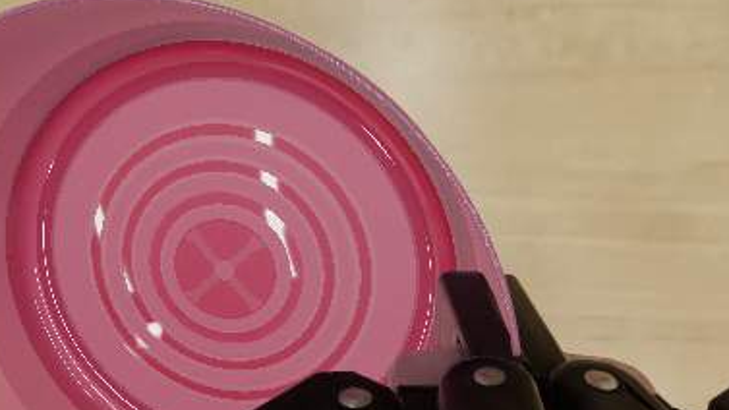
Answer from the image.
| closer: pixel 728,403 or pixel 474,109 | pixel 728,403 |
| pixel 633,39 to pixel 693,157 straight line | 0.036m |
| pixel 633,39 depth value | 0.248m |
| 3D dist pixel 474,109 to pixel 430,12 | 0.030m |
